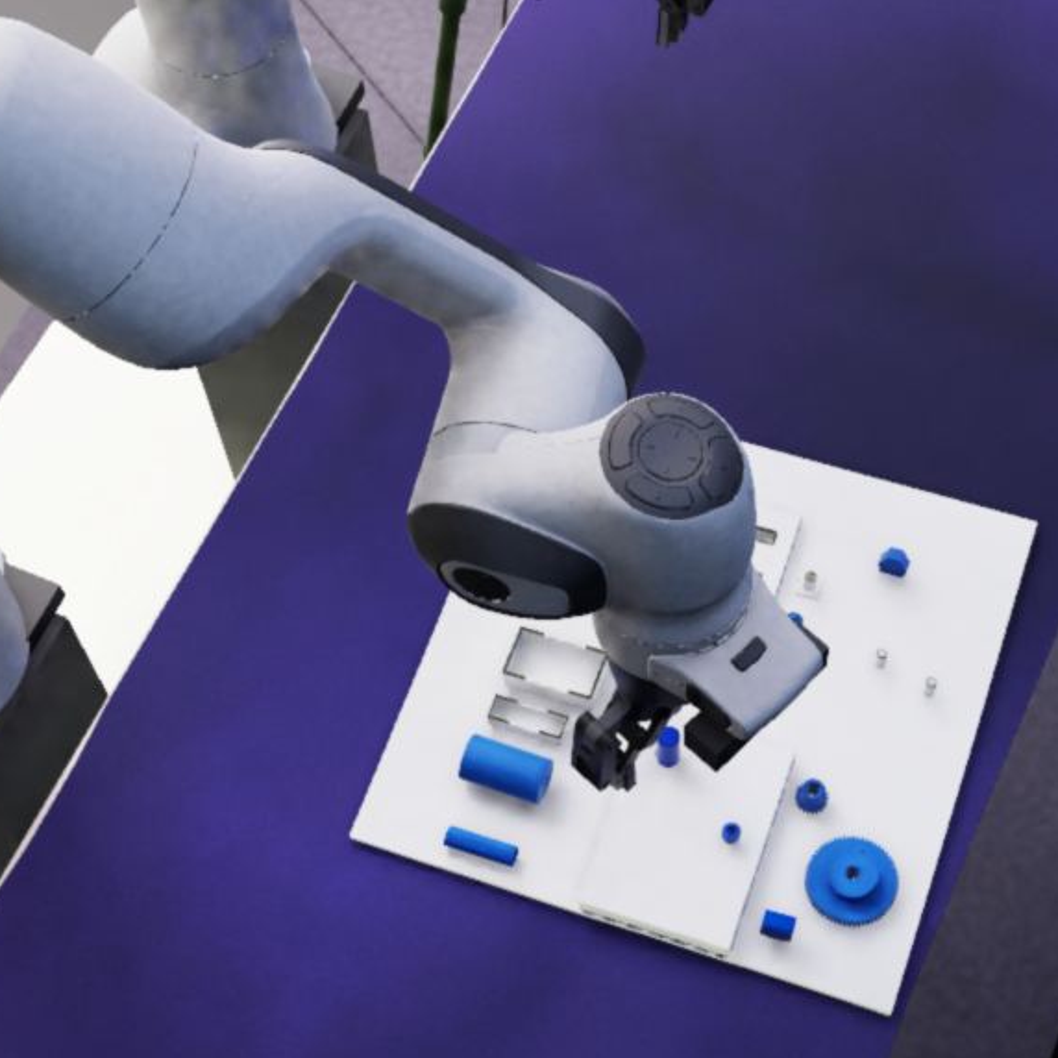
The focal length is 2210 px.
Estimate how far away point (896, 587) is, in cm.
157.5
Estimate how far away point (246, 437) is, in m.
2.104
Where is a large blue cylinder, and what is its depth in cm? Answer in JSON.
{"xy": [500, 761], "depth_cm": 150.4}
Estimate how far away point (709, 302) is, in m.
1.695
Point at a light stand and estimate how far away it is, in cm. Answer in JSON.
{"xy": [448, 32], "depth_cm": 220.3}
